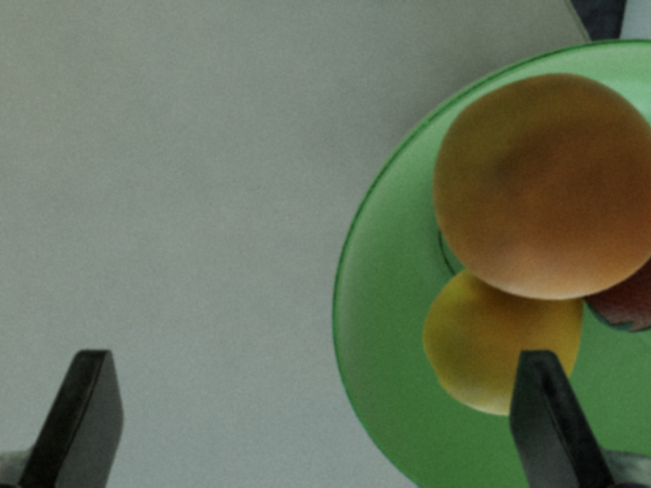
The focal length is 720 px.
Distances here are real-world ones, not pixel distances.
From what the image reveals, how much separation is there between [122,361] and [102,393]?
170 millimetres

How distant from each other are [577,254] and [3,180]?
213 millimetres

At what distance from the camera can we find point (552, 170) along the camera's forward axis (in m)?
0.196

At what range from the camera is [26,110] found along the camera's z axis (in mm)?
271

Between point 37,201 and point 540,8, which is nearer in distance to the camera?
point 540,8

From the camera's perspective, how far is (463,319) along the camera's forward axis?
247 mm

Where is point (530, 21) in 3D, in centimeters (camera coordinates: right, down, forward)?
(7.4, -8.1, 26.3)

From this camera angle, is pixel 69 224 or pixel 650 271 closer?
pixel 650 271

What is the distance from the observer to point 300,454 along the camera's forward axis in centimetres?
32.2

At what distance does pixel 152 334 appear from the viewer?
0.302m

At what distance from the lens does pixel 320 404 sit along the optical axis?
1.029 feet

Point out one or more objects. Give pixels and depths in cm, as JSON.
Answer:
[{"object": "orange fruit", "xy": [547, 227], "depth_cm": 19.8}]

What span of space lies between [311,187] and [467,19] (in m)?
0.085

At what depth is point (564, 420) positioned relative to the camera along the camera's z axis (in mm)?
130

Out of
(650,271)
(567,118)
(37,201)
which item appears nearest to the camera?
(567,118)

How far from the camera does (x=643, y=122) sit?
0.690 ft

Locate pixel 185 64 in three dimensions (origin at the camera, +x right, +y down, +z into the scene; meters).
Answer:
(-0.052, -0.067, 0.266)

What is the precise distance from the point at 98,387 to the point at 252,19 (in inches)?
6.48
